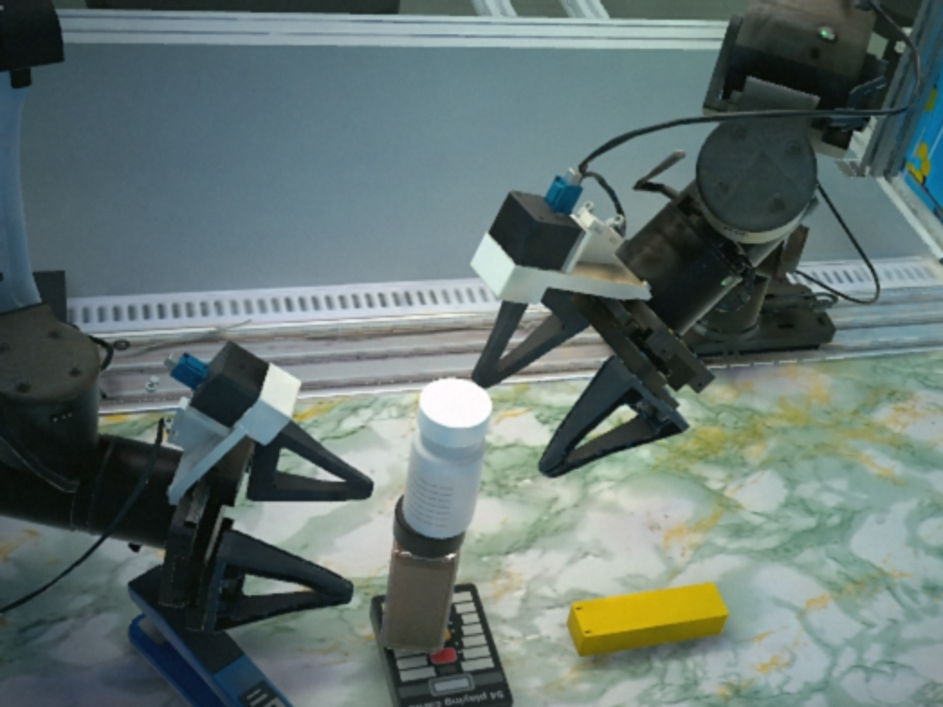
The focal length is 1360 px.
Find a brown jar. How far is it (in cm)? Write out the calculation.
Location: (406, 590)
Edges: (386, 592), (452, 601)
Size in pixels = sqrt((452 - 386)**2 + (601 - 592)**2) = 67 px
Physical size ~ 4.0 cm
Distance = focal length * physical size / size in pixels = 1360 * 4.0 / 67 = 81.2 cm
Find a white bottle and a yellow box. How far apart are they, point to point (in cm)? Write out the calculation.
White bottle: pixel (437, 482), depth ~ 74.4 cm
Yellow box: pixel (684, 606), depth ~ 90.4 cm
Difference across the image ~ 17.7 cm
Depth difference = 90.4 - 74.4 = 16.0 cm
Total distance = sqrt(difference across the image**2 + depth difference**2) = sqrt(17.7**2 + 16.0**2) = 23.9 cm
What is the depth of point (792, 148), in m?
0.633
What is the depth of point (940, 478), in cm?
107.9
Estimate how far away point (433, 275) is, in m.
1.158
